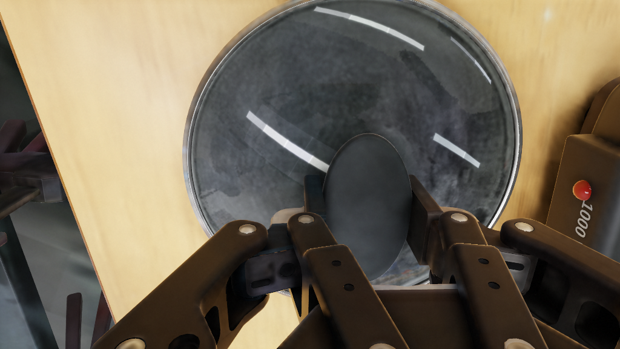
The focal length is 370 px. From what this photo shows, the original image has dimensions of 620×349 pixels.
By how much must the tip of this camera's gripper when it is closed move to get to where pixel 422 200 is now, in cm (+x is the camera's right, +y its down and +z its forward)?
(1.9, 0.1, -3.0)

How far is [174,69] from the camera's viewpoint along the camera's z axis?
0.205m

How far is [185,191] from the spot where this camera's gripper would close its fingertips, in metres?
0.120

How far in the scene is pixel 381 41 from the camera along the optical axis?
15.9cm

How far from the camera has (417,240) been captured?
0.140 meters

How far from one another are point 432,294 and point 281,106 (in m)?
0.103

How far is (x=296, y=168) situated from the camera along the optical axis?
0.172 m

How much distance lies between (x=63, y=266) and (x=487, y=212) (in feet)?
4.202

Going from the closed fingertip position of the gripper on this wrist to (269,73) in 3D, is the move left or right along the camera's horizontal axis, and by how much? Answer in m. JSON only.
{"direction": "left", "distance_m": 0.040}

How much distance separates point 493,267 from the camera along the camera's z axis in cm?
9.0

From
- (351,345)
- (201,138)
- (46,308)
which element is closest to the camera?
(351,345)

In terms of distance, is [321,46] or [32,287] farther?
[32,287]

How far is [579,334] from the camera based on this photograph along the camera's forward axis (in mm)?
102

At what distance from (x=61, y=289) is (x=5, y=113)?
55.5cm

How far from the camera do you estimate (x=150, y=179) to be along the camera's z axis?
9.07 inches

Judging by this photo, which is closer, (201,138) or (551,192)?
(201,138)

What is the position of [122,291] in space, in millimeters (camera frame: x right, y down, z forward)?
(-132, 82, 263)

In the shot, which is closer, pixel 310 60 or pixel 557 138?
pixel 310 60

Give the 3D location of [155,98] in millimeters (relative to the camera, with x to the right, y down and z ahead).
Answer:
(-87, -43, 211)

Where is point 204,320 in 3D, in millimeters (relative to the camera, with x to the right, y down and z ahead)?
(-23, 31, 80)

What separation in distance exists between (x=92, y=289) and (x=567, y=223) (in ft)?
4.288

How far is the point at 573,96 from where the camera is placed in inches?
8.47

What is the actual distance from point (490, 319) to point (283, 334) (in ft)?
0.762

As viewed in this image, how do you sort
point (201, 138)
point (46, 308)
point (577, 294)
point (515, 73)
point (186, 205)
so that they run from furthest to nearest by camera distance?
point (46, 308) → point (186, 205) → point (515, 73) → point (201, 138) → point (577, 294)

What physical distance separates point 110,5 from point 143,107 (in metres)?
0.053

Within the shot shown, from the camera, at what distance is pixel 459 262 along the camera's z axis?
93 mm

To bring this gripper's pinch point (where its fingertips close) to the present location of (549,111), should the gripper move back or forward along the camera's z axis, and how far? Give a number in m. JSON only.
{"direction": "forward", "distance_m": 0.051}
